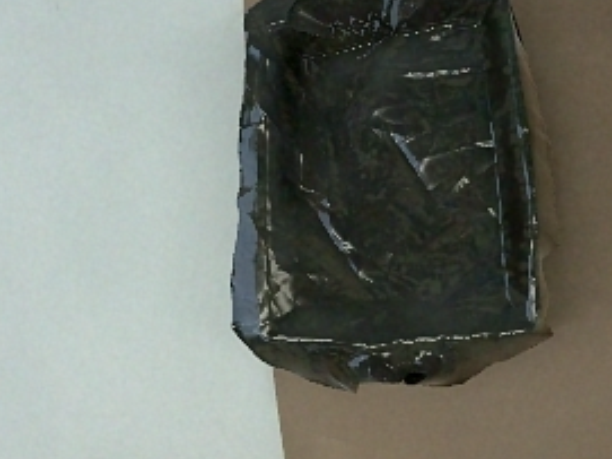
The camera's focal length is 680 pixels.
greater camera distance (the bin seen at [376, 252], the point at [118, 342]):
The point at [118, 342]
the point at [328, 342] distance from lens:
585 mm
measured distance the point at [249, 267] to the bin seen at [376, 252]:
114 mm
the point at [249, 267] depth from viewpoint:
610 mm
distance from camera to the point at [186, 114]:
767 mm
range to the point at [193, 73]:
768 mm
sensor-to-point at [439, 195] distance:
597 mm
